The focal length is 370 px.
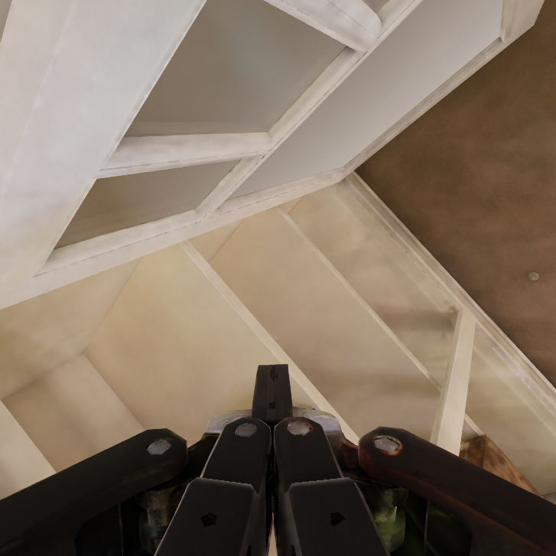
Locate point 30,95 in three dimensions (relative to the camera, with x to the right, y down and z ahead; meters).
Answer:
(-0.095, -0.070, 0.142)

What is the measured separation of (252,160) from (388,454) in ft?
1.142

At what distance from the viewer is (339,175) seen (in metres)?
0.872

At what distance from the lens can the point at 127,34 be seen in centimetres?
14.1

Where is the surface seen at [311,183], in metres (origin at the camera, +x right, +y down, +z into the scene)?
(0.066, -0.185, 0.734)

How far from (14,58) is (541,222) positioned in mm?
1038

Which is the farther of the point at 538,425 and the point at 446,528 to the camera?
the point at 538,425

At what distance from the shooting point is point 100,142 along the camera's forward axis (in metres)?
0.189

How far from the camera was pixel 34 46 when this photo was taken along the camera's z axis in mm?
132

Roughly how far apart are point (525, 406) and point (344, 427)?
2.383 ft

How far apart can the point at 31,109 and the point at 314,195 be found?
928 mm

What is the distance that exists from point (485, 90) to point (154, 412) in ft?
3.247

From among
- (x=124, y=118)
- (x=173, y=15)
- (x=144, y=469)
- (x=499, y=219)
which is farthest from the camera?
(x=499, y=219)

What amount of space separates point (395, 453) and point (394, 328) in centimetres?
103.6

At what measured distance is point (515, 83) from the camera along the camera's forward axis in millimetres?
818

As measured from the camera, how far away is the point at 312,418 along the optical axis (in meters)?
0.098

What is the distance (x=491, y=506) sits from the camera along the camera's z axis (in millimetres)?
61

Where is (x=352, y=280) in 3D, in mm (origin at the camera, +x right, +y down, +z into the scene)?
(213, 7, 1070)

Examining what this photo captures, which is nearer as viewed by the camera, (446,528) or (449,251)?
(446,528)

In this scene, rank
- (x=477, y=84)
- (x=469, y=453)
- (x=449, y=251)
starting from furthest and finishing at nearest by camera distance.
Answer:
(x=449, y=251)
(x=477, y=84)
(x=469, y=453)

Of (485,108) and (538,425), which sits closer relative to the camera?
(485,108)

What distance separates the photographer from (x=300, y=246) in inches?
29.68

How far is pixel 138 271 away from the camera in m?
0.578
